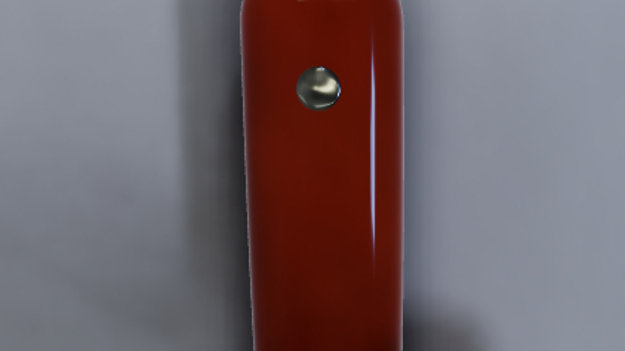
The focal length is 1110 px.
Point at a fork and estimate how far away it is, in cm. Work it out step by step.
Pixel: (317, 261)
Edges: (253, 350), (402, 350)
Span in the image = 402 − 253 = 149 px
Physical span ≈ 1.7 cm
Distance from the camera = focal length × physical span ÷ span in the image = 1110 × 1.7 ÷ 149 = 12.7 cm
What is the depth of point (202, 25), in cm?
13.0
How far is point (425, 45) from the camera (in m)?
0.131
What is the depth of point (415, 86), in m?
0.131
